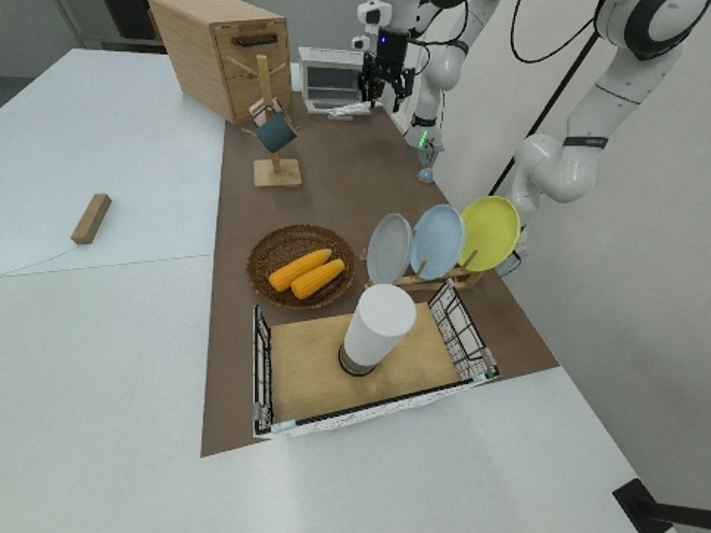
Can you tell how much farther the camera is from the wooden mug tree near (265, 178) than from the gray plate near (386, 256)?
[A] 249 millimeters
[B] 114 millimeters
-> A
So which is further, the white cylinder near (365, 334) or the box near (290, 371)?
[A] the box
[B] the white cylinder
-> A
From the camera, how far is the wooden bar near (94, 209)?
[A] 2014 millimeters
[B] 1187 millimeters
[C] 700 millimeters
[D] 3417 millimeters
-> C
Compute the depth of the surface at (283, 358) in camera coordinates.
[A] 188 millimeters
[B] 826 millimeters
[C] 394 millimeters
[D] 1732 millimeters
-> C
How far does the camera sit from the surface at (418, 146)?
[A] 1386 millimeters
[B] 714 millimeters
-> A
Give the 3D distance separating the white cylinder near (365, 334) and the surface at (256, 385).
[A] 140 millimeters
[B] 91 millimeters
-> A
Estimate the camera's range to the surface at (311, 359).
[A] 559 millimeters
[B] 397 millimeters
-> B
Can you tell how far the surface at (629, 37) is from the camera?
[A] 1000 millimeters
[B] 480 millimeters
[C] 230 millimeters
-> B
